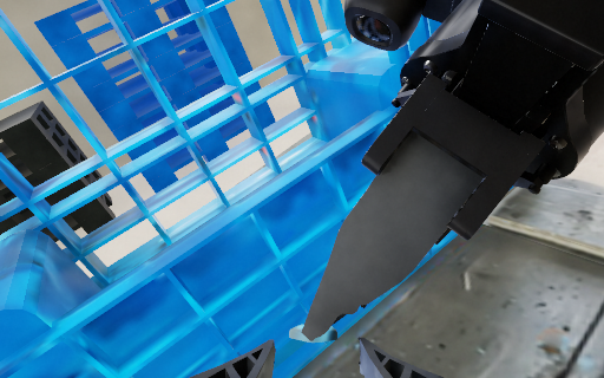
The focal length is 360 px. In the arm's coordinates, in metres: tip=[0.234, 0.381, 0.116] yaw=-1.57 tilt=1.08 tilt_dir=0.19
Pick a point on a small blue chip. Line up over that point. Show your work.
Small blue chip: at (330, 333)
Where the gripper would land: below the picture
Error right in the picture ~ 0.003 m
Error up in the picture ~ 0.014 m
Picture right, in the arm's axes = (cos(yaw), sin(yaw)) = (cos(-1.57), sin(-1.57)) = (0.001, -1.000)
Picture up, in the arm's axes = (-sin(yaw), cos(yaw)) = (1.000, 0.001)
Move = error right * picture right + error up * picture up = 0.003 * (0.001, -1.000) + 0.014 * (1.000, 0.001) = (0.014, -0.003) m
Goal = tip + move = (0.234, 0.381) + (0.014, -0.003) = (0.248, 0.378) m
Length of the move = sqrt(0.014**2 + (-0.003)**2) = 0.014 m
Already lined up (within 0.02 m)? 0.014 < 0.02, so yes
